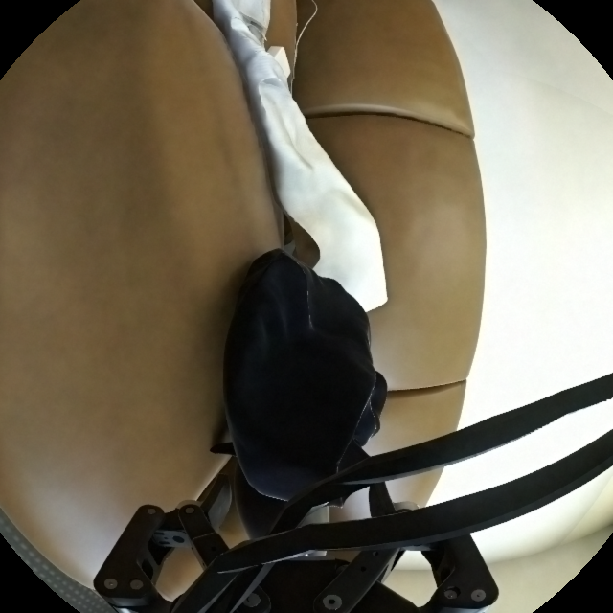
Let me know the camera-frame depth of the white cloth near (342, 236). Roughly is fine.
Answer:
I'd estimate 38 cm.
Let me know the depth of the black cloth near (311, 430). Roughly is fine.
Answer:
I'd estimate 13 cm.
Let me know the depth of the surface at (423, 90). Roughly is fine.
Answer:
I'd estimate 39 cm.
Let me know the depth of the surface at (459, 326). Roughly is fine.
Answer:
I'd estimate 48 cm.
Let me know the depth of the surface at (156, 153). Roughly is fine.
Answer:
I'd estimate 12 cm.
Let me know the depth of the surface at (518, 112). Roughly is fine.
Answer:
I'd estimate 45 cm.
